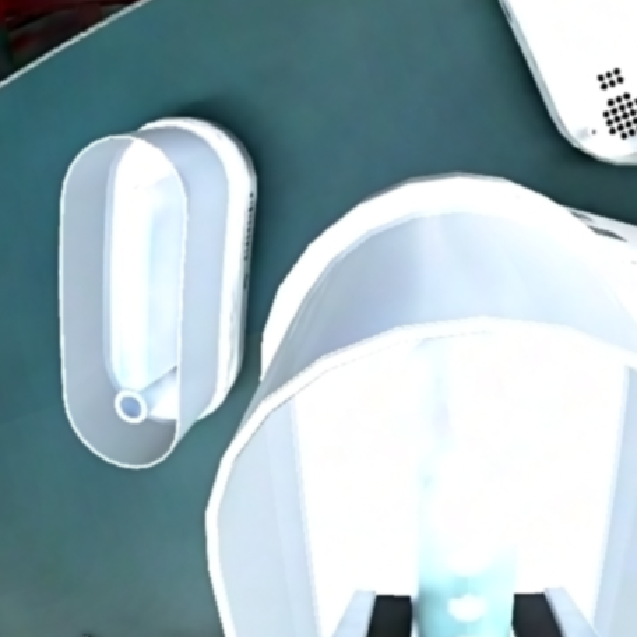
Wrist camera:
range the spot at pixel column 588, row 566 to the white vented cover near column 609, row 55 (cm):
29
the white vented cover near column 609, row 55 z distance from camera (cm):
32
farther-by the spot at pixel column 602, row 32 vs the spot at pixel column 414, row 398 (cm):
20
